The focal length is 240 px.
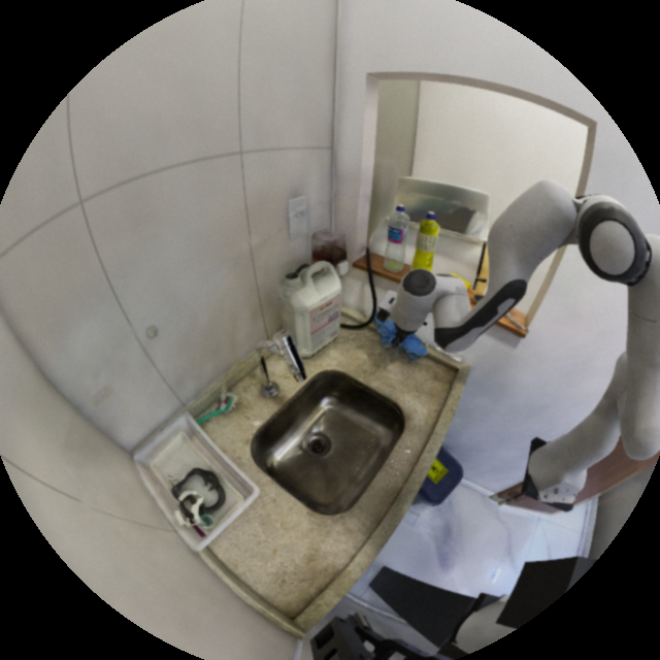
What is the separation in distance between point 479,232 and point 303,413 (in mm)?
860

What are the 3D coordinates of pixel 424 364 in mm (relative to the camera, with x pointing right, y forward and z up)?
(315, 766, -115)

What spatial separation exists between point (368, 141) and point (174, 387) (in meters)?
0.86

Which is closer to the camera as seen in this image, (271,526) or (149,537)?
(149,537)

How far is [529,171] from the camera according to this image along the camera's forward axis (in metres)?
0.72

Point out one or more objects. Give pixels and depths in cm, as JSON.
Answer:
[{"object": "yellow dish soap bottle", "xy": [429, 235], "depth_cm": 59.8}, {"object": "shallow tray", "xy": [172, 460], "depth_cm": 44.8}, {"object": "nearly empty plastic bottle", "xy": [394, 228], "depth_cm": 64.7}, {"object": "chrome faucet", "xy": [288, 343], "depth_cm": 42.5}, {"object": "white disinfectant jug", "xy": [315, 312], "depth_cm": 65.9}]

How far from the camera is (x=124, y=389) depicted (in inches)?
15.26

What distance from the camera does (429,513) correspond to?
1026mm

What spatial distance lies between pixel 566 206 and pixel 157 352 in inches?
30.99

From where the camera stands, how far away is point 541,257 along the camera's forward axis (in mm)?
273

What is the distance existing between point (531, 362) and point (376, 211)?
0.88 metres

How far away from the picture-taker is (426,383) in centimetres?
71.0

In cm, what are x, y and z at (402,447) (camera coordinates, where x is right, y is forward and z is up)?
(18.7, 55.8, -30.1)

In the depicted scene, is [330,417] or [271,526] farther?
[330,417]

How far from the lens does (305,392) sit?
733mm

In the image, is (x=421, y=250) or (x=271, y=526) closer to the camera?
(x=271, y=526)

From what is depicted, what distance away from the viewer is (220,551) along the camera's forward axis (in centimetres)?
33.8

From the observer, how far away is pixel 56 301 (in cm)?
21.4
